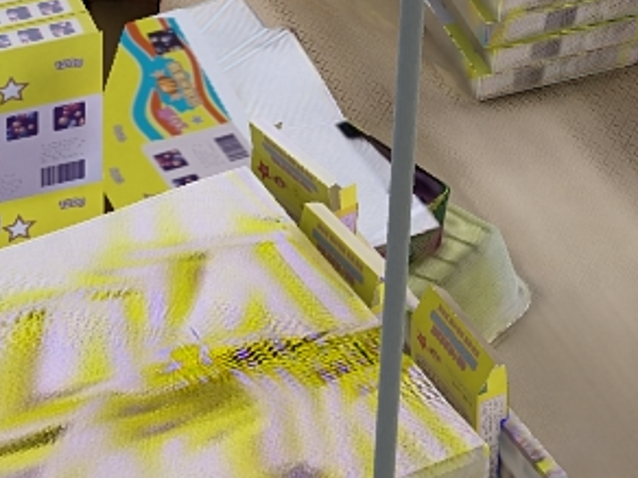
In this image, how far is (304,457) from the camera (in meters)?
3.000

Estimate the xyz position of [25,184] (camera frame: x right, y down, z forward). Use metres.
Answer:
(-0.224, -0.042, 3.272)

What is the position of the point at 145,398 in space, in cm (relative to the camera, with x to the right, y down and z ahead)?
(-12.3, 11.3, 304.2)

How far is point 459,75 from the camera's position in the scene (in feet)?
12.738

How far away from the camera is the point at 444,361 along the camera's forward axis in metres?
3.121

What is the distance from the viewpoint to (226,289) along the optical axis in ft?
10.271

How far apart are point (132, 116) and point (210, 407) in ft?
2.004

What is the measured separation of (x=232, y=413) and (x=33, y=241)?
0.234 meters

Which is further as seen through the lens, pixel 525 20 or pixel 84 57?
pixel 525 20

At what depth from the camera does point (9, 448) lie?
299.6 cm

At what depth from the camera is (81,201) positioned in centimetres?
331.4

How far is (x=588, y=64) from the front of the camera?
388.2 centimetres

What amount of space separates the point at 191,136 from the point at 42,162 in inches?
13.27

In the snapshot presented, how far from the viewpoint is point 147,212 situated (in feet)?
10.470

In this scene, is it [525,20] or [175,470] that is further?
[525,20]

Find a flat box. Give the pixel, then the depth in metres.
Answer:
[586, 16], 3.846 metres

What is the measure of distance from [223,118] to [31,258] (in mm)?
489
